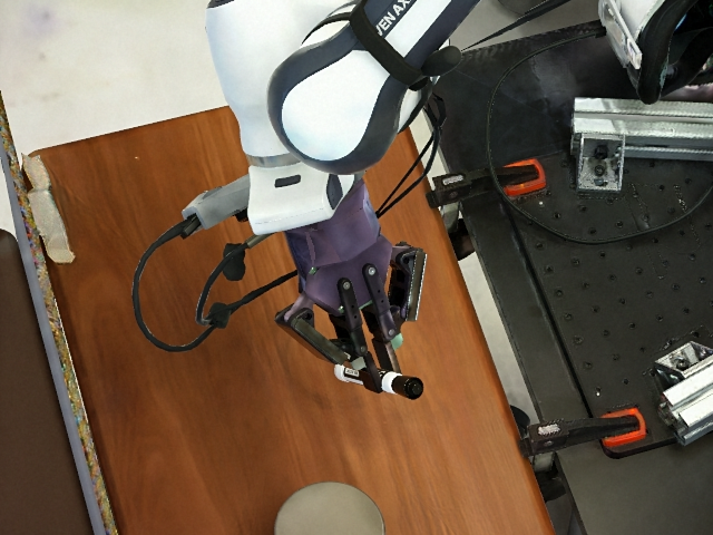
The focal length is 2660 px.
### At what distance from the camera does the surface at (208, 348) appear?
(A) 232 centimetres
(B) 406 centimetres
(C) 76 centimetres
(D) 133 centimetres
(A)

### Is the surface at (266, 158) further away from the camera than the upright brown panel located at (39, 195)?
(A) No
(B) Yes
(A)

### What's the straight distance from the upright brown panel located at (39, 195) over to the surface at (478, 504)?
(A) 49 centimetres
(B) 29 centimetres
(A)

